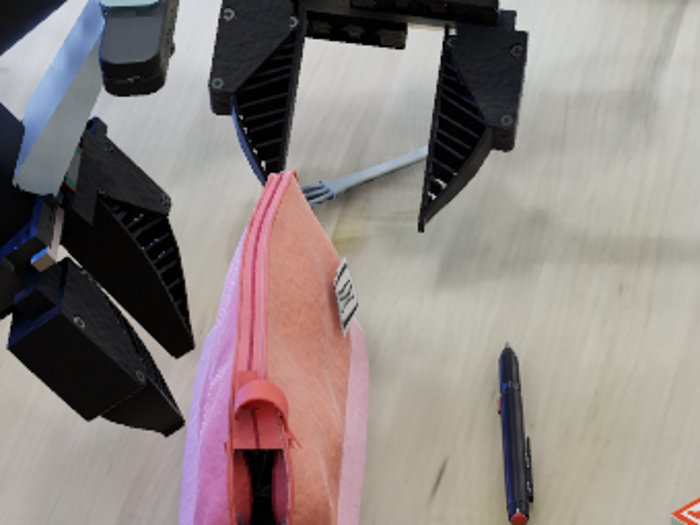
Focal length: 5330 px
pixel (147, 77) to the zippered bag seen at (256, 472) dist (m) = 0.4
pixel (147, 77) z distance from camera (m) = 2.0
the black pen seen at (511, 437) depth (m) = 2.4
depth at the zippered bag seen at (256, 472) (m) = 2.3
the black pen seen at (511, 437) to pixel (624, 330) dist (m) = 0.1
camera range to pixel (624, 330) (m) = 2.5
